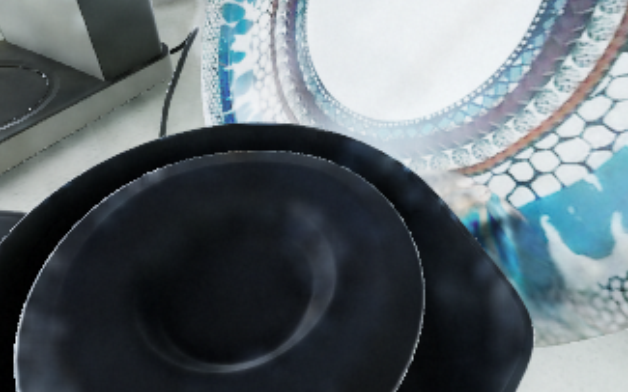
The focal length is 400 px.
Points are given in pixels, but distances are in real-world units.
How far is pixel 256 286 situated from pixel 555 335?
14.5 cm

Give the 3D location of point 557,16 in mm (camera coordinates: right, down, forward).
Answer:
(122, -90, 181)

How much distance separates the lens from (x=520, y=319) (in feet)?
0.340

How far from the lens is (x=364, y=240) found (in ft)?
0.371

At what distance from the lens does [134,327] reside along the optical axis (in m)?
0.101

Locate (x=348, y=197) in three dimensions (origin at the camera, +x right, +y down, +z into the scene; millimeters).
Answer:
(12, -1, 123)

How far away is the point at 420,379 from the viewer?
0.387ft

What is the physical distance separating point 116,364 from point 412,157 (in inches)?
7.41

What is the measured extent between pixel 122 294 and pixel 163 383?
27mm

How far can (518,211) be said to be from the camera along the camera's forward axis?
199 mm

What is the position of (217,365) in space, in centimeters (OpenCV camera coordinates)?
(-2.3, 4.0, 10.3)

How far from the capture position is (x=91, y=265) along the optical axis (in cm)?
10.9

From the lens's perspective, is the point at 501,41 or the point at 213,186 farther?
the point at 501,41

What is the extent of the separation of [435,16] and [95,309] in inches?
8.73

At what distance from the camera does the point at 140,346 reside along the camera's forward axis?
0.318ft

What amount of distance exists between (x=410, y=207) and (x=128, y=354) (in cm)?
9.3

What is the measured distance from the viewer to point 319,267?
0.118 metres

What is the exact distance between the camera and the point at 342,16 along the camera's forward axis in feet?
0.893

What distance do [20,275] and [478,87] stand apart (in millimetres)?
211
